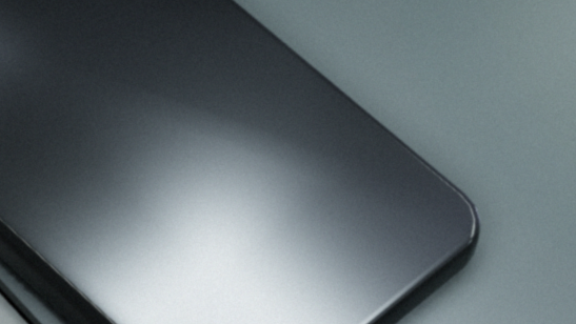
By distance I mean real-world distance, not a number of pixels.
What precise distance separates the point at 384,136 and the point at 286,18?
0.040m

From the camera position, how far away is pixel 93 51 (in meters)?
0.472

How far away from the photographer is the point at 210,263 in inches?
17.55

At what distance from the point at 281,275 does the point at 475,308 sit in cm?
3.8

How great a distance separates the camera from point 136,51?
1.553ft

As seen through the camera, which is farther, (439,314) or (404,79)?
(404,79)

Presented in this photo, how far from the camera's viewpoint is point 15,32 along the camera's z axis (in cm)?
47.3

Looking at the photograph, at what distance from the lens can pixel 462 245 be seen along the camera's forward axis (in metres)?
0.455

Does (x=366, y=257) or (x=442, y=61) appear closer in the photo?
(x=366, y=257)

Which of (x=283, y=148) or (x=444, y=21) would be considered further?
(x=444, y=21)

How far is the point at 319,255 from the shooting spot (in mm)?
449

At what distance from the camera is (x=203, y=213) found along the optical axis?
1.484ft

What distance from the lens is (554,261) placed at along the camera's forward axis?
0.466 metres

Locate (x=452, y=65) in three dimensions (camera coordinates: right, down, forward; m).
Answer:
(0.033, -0.019, 0.492)

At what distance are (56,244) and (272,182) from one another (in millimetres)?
42

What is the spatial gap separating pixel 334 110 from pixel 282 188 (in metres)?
0.021

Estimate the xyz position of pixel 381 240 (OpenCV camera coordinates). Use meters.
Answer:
(0.017, 0.014, 0.453)

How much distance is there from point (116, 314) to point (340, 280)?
0.136 ft

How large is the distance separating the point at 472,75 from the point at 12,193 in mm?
98

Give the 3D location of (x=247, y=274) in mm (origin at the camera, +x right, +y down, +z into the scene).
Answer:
(-7, 20, 445)

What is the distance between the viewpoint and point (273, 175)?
0.459m
